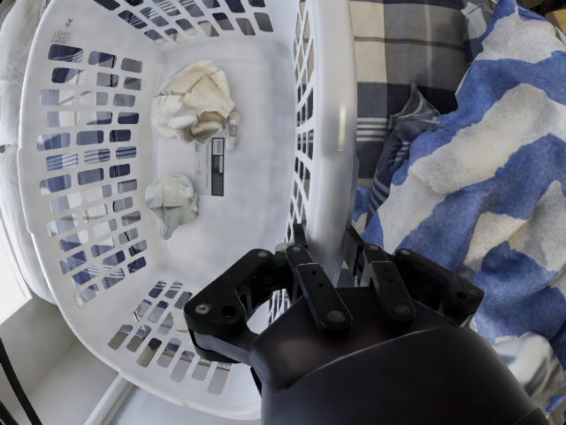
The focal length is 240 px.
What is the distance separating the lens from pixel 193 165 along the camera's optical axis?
41.3 centimetres

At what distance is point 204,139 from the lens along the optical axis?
0.979ft

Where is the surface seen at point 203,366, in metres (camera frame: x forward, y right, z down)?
(1.108, -0.439, 0.852)

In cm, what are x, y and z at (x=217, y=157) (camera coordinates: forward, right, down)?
(40.1, -11.4, -9.6)

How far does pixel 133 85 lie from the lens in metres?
0.399

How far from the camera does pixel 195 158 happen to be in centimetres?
40.9

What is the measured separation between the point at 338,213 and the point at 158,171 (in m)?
0.416

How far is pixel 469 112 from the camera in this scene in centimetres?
19.6

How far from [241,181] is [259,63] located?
20.4cm

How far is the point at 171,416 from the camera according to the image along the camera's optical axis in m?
0.777

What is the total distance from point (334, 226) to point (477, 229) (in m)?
0.122

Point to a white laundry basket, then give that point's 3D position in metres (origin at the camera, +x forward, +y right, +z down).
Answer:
(261, 90), at (0.358, -0.035, -0.197)

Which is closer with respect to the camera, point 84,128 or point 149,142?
point 84,128

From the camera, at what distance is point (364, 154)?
0.372 metres

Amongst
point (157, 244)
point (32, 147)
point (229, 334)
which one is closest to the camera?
point (229, 334)

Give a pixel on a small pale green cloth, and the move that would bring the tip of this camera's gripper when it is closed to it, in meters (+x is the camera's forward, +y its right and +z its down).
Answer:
[169, 197], offset (0.198, -0.218, -0.042)

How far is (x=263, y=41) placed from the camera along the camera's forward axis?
0.324m

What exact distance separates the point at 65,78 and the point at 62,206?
373mm

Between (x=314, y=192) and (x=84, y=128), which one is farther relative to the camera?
(x=84, y=128)

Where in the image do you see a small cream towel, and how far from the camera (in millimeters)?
(199, 102), 300 millimeters
